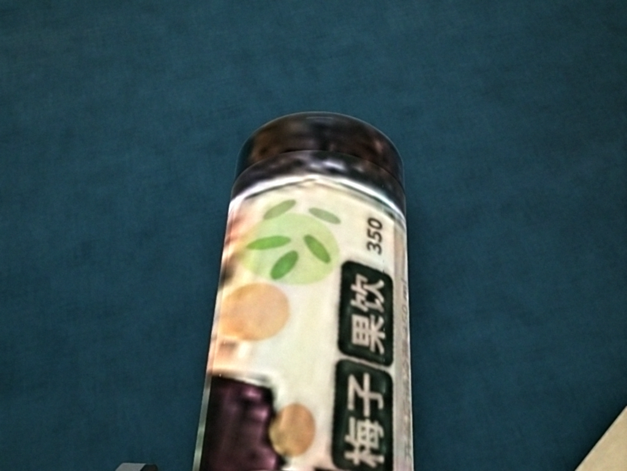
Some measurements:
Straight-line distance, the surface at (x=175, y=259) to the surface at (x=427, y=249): 11 centimeters.
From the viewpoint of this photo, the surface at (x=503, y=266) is 26 centimeters away.
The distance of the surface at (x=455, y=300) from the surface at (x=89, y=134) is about 19 centimeters.
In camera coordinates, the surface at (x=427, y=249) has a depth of 27 centimeters.
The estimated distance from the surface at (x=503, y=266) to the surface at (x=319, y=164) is 10 centimeters.
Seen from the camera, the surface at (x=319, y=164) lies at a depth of 21 centimeters.
